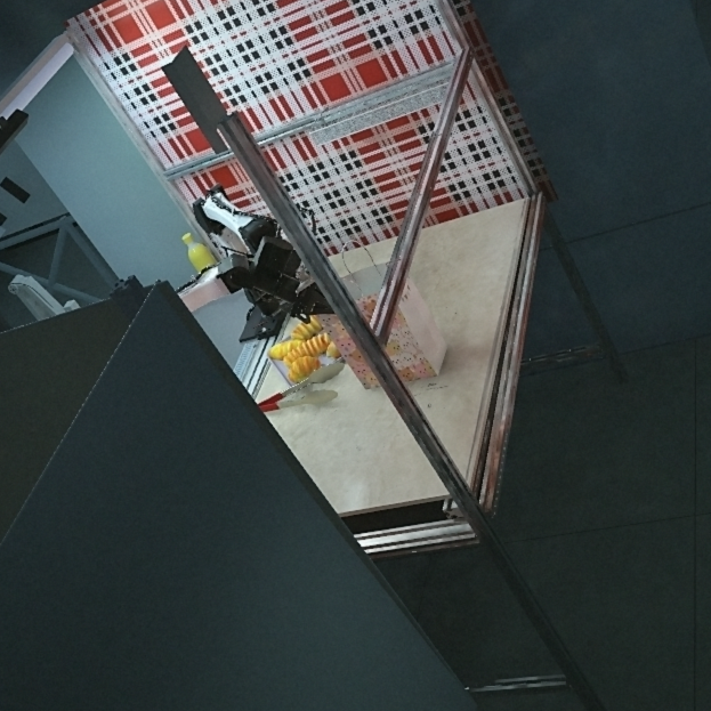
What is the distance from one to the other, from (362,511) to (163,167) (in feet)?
4.788

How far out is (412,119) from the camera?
3.050 m

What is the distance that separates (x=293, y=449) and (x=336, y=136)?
3.029ft

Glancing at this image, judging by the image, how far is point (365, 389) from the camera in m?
2.715

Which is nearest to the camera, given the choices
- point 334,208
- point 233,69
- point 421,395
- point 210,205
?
point 421,395

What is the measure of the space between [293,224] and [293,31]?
1.309 metres

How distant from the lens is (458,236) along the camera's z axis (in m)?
3.071

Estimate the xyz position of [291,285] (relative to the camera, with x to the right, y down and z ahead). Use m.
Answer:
(-0.148, -0.161, 2.517)

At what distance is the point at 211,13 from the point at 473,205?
914mm

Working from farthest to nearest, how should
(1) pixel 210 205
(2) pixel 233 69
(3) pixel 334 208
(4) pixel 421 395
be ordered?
(3) pixel 334 208
(2) pixel 233 69
(1) pixel 210 205
(4) pixel 421 395

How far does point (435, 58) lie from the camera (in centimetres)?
291.2

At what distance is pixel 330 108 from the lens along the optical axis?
3.058m

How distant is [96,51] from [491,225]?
4.053ft

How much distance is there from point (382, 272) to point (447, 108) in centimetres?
41.7

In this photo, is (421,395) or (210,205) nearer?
(421,395)

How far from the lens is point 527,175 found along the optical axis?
3.046m

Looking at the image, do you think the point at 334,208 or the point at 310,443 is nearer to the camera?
the point at 310,443

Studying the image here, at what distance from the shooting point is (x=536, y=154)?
119.21 inches

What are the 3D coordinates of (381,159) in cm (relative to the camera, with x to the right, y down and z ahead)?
(7.6, -56.8, 315.8)

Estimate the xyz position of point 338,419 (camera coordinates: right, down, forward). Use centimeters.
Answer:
(-4.2, 15.7, 267.6)

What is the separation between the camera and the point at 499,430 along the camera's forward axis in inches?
94.34

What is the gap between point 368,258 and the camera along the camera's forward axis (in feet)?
10.593

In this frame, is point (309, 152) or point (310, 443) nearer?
point (310, 443)
